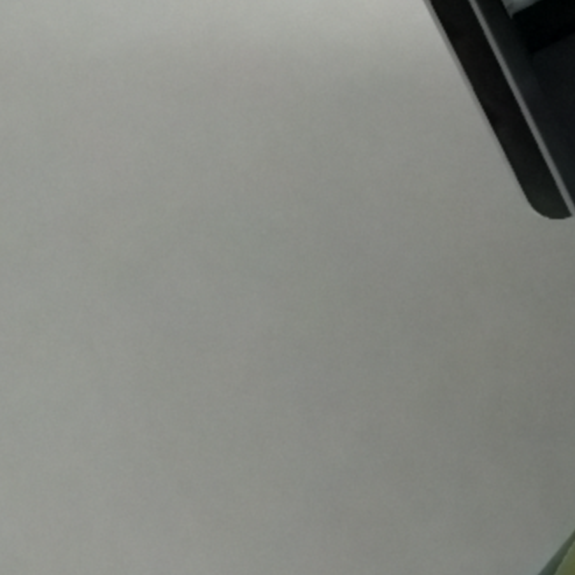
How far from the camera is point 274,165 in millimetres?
762

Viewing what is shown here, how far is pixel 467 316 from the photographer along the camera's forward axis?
68.6cm

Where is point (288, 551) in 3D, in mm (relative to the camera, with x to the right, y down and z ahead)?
(0, 51, 672)

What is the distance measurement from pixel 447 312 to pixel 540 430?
0.05 m

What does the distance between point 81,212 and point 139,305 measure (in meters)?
0.05

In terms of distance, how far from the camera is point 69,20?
859 mm

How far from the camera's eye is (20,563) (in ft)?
2.37

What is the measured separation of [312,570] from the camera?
2.178 ft

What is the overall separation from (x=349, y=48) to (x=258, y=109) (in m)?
0.03

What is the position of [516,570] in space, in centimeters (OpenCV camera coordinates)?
(4.2, 5.2, 62.9)

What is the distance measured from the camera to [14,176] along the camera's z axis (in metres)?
0.83

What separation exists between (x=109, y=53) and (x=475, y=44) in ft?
1.39

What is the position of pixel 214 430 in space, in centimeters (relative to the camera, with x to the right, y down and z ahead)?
(-1.5, 2.9, 71.2)

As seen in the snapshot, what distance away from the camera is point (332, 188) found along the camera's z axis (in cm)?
74.3

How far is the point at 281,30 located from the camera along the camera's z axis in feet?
2.62

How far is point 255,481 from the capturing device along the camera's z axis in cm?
69.3
